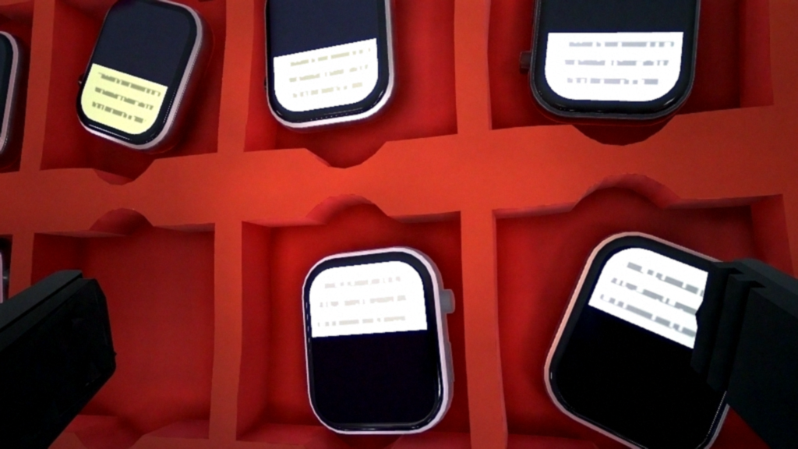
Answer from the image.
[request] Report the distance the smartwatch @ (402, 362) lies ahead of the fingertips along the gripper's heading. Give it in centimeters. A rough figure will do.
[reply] 6 centimeters
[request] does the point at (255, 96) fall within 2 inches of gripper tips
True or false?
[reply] false
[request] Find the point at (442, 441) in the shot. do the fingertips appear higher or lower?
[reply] higher
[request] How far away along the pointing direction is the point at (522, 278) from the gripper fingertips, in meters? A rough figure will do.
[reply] 0.07 meters
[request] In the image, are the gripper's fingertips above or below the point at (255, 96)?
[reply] below
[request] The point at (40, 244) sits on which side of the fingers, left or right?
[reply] left
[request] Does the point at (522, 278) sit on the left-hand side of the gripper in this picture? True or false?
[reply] false
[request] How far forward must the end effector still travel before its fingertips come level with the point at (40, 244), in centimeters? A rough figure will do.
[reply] 9 centimeters
